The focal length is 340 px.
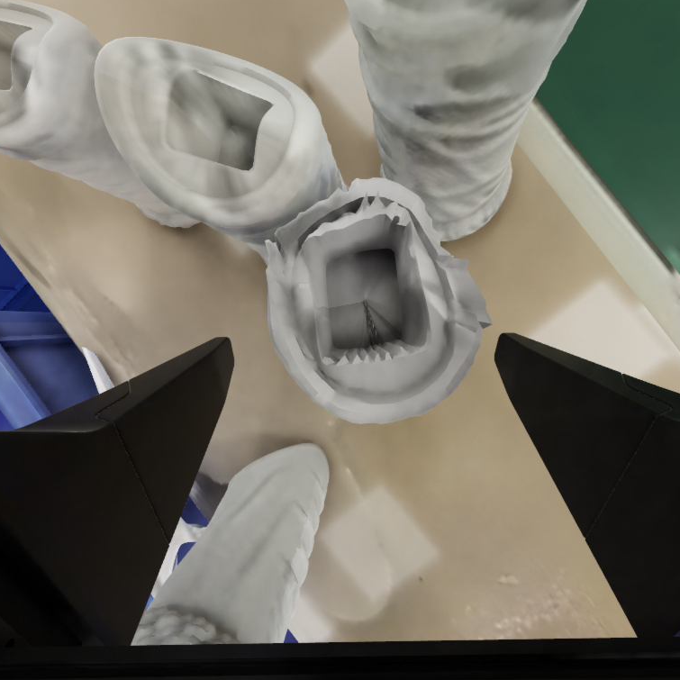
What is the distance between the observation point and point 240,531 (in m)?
0.150

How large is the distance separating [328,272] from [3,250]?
3.089ft

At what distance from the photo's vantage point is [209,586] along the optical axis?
4.97 inches

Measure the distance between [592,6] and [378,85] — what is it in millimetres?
203

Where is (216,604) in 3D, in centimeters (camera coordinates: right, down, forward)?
(-4.5, 9.6, 12.1)

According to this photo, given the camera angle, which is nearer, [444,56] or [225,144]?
[444,56]

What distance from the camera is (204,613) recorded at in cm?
11.8

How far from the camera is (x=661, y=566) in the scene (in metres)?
0.060

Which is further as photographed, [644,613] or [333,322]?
[333,322]

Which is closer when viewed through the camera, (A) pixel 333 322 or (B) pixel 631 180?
(A) pixel 333 322

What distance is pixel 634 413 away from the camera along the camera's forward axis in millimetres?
63

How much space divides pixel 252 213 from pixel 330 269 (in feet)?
0.096

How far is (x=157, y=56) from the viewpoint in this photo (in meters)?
0.091

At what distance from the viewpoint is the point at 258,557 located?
14.0cm

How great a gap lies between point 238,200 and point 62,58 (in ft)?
0.266

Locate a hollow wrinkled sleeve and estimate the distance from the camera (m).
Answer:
(328, 321), 0.107 m

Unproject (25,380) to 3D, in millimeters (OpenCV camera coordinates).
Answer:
(-190, 24, 204)

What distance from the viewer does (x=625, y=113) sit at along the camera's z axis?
199 mm
